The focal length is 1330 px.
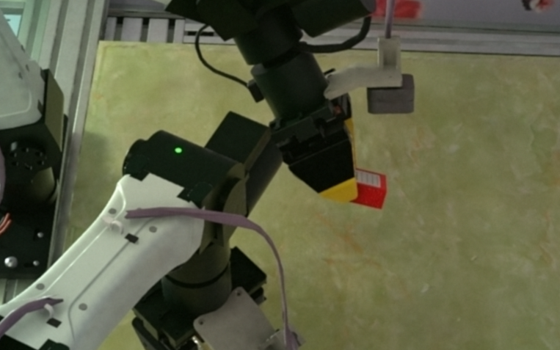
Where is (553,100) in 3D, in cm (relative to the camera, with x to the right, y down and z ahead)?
(29.8, -8.1, 144.3)

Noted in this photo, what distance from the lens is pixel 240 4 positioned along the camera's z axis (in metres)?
1.089

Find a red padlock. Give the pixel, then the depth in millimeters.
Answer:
(373,191), 1205 millimeters

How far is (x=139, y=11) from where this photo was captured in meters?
1.588

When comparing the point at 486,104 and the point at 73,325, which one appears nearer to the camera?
the point at 73,325

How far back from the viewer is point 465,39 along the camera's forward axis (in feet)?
4.999

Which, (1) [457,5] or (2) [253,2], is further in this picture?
(1) [457,5]

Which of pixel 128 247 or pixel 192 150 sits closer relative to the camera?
pixel 128 247

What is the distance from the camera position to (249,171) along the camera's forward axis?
1.055m

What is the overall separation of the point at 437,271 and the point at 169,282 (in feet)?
1.135

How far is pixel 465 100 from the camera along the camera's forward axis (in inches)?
56.76

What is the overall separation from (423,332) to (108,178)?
0.362 meters

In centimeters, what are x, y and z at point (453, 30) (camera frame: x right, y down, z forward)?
(20.5, -17.2, 157.6)

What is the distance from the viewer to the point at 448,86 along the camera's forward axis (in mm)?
1454

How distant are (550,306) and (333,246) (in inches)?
8.67

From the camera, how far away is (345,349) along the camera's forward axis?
1.258 metres

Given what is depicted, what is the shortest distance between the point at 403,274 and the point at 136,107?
347mm

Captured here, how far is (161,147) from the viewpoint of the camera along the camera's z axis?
96.8cm
